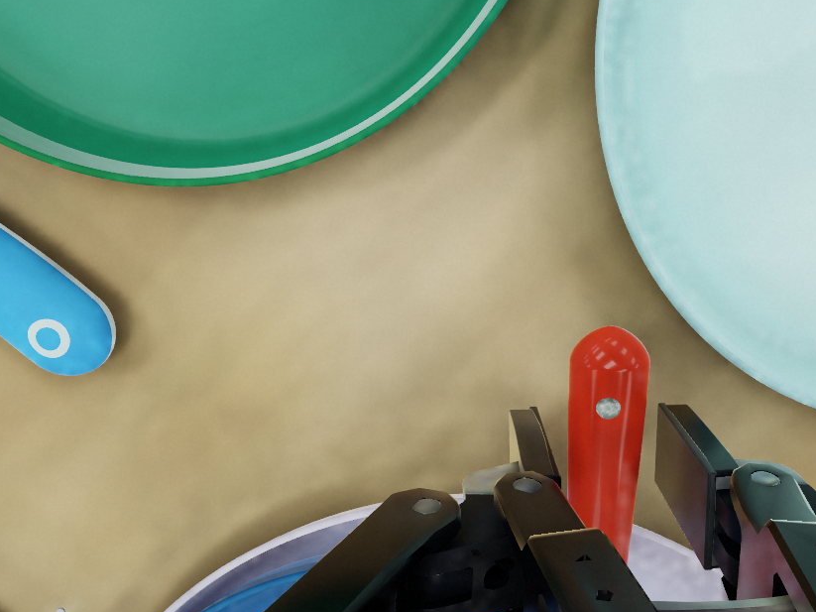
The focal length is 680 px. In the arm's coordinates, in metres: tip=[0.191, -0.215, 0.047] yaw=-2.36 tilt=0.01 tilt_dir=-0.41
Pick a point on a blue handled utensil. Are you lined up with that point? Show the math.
Blue handled utensil: pixel (1, 276)
Spot straight below the gripper: (575, 402)
Error right in the picture ≈ -0.147 m
Error up in the picture ≈ 0.045 m
Picture right, in the arm's axes = (cos(yaw), sin(yaw)) = (cos(-2.36), sin(-2.36)) = (-0.710, -0.704)
Picture up, in the arm's axes = (-sin(yaw), cos(yaw)) = (0.704, -0.710)
Move = error right × picture right + error up × picture up = -0.147 × (-0.710, -0.704) + 0.045 × (0.704, -0.710) = (0.136, 0.072) m
Goal = tip + move = (0.191, -0.215) + (0.136, 0.072) = (0.327, -0.143) m
Distance to move = √(0.136² + 0.072²) = 0.154 m
Lined up (within 0.02 m)? 0.154 ≥ 0.02, so no
